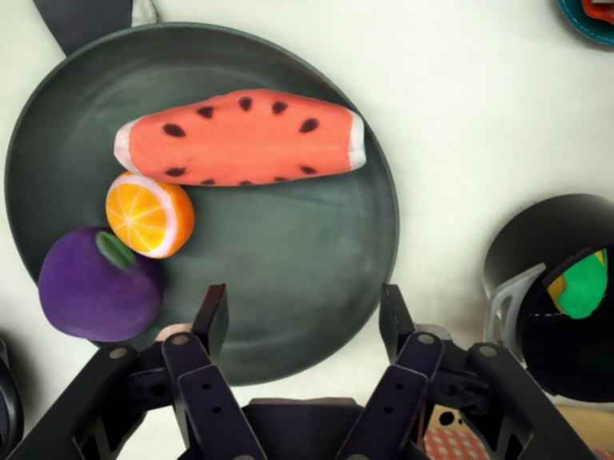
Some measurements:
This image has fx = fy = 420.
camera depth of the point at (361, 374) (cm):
35.8
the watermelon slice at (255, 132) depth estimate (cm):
22.4
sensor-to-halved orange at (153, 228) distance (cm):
25.3
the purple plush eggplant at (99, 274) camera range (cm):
25.5
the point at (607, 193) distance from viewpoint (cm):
28.6
